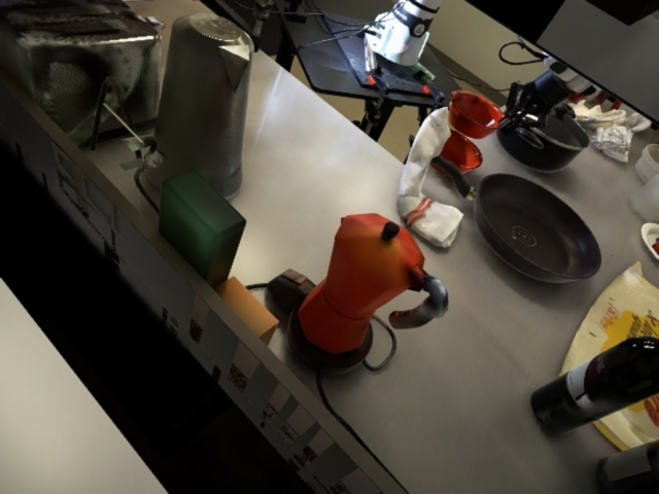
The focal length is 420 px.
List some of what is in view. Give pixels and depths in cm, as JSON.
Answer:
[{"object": "red bowl", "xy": [473, 116], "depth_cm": 110.9}, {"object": "black pot", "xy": [543, 153], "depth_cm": 115.8}, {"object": "dark wine bottle", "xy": [598, 396], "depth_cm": 58.2}, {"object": "dark frying pan", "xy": [506, 212], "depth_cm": 101.5}, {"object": "red moka pot", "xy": [373, 269], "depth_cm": 45.2}, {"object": "green coffee package", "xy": [205, 218], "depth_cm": 46.7}]

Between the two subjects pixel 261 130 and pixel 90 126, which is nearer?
pixel 90 126

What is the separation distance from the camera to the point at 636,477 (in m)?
0.58

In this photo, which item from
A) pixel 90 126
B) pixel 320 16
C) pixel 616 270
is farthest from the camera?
pixel 320 16

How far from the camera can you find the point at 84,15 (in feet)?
2.15

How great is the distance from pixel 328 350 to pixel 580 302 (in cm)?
63.5

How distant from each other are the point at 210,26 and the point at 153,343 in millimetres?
550

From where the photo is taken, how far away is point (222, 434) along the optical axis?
137.0cm

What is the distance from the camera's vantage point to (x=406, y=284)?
1.510ft

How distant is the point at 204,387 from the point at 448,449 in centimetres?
56.8

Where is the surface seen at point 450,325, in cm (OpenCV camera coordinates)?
(21.2, 13.8, 73.8)

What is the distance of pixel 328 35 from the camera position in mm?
1412

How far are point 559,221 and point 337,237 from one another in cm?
80.1

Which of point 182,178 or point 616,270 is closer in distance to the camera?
point 182,178

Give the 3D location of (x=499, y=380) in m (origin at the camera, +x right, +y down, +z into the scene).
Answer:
(0.282, 0.221, 0.698)

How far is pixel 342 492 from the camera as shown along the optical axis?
51.0 centimetres

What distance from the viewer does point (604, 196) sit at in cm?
127.5

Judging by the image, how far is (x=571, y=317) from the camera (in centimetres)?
86.2
